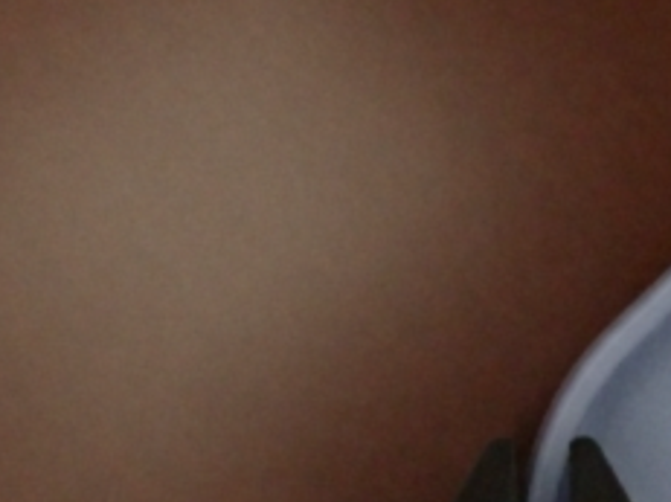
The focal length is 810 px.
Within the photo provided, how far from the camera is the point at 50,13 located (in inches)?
6.45

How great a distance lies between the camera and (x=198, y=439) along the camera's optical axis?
0.510 feet

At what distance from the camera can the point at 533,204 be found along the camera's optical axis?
0.535 ft

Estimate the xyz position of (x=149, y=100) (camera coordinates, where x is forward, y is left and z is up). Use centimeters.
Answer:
(16.3, 3.3, 2.9)

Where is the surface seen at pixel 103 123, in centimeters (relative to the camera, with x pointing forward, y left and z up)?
(16.2, 4.1, 2.5)

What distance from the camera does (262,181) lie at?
16.2 centimetres

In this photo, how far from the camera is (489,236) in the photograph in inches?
6.37

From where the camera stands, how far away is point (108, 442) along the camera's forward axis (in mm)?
155

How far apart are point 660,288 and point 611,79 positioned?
0.266 feet

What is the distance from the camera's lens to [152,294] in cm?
15.8

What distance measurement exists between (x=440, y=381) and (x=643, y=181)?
6.0 centimetres

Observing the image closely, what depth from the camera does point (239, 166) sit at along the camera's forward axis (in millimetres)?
162

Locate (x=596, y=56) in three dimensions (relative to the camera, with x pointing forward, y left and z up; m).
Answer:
(0.168, -0.057, 0.043)

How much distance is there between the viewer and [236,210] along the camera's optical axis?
16.1 cm
